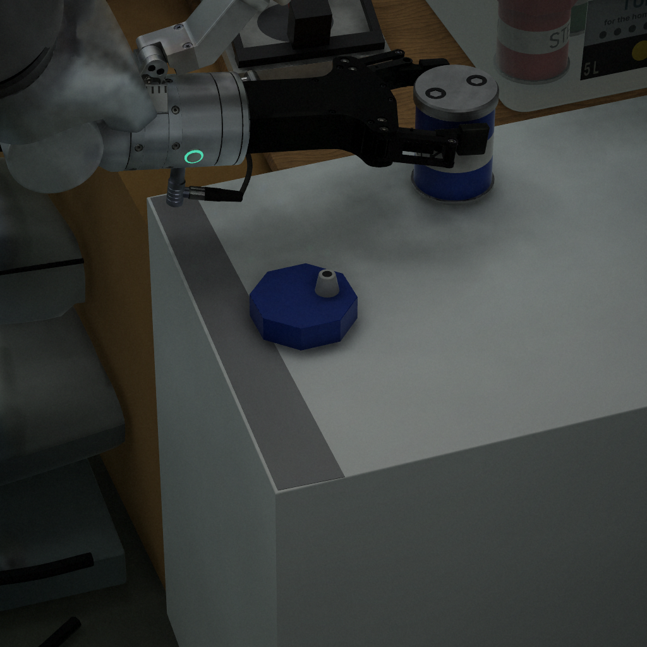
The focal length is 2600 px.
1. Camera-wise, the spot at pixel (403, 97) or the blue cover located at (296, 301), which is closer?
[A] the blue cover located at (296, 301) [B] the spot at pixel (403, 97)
A
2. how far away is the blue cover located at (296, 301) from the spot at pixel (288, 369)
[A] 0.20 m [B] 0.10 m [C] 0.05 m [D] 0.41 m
C
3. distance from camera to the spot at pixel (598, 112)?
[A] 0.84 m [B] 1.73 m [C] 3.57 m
B
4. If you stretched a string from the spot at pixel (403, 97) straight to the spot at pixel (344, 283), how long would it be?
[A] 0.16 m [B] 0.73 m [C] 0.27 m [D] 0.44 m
C
